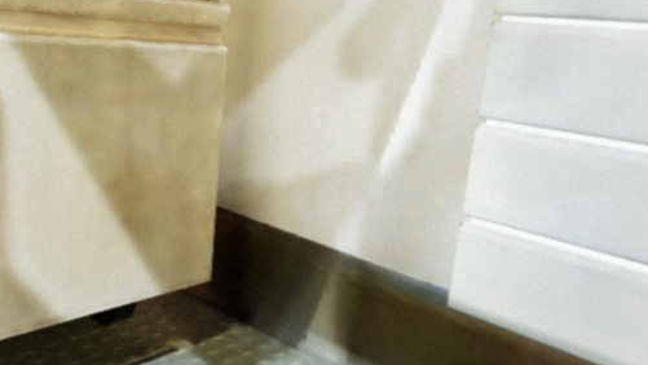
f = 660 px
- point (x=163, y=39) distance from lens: 0.62 m
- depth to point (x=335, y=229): 0.74 m
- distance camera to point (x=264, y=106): 0.80 m
